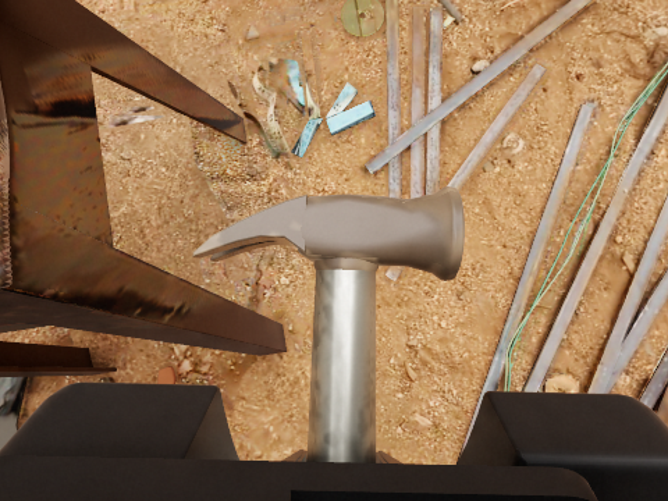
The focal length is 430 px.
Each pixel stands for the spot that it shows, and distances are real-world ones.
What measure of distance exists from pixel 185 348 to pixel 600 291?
580 millimetres

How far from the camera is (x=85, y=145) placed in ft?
0.765

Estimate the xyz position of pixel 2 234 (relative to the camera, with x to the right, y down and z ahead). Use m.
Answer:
(-0.127, -0.006, 0.167)

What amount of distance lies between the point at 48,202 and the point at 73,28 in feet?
0.364

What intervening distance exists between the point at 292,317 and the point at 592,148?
48.2 centimetres

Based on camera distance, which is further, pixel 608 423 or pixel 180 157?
pixel 180 157

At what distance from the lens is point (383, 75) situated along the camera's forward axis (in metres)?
0.621

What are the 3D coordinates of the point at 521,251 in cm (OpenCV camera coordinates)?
(26.2, 0.1, 59.1)

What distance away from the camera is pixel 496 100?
607mm

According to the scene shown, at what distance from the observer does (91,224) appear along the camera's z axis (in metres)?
0.225

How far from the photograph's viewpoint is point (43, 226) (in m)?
0.192

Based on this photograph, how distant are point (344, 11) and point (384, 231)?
1.977 ft

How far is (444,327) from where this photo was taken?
58.9 cm

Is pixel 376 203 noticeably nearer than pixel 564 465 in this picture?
No

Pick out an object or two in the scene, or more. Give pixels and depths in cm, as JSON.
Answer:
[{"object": "long metal strip", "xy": [624, 189], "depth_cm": 57.8}]

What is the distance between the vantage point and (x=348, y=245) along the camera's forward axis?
13.3cm

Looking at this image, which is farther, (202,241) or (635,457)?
(202,241)

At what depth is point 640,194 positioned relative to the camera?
583 millimetres
